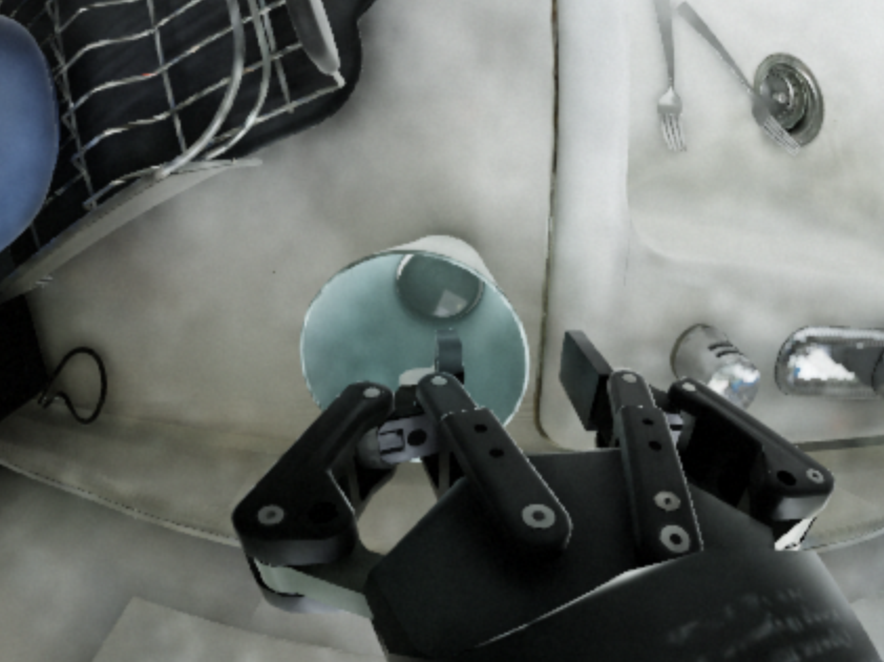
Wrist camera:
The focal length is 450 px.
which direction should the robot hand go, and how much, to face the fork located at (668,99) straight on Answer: It needs 0.214 m to the right and 0.144 m up.
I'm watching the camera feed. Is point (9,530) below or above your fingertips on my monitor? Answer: Point (9,530) appears below the fingertips in the camera image.
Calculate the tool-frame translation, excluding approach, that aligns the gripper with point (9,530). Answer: Aligning the claw with point (9,530) in the gripper's own frame takes 0.411 m to the left and 0.177 m down.
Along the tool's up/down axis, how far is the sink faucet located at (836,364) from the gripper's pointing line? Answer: Approximately 0.046 m down.
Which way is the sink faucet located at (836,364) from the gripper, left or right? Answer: It's right for the sink faucet located at (836,364).
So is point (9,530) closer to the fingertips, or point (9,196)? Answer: Nearer: point (9,196)
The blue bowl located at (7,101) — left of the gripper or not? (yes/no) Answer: Yes.
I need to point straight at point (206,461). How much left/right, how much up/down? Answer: 0.225 m to the left and 0.161 m down.
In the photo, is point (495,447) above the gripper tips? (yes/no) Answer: No.
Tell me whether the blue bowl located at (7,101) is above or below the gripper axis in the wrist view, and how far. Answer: Moving 0.134 m up aligns it.
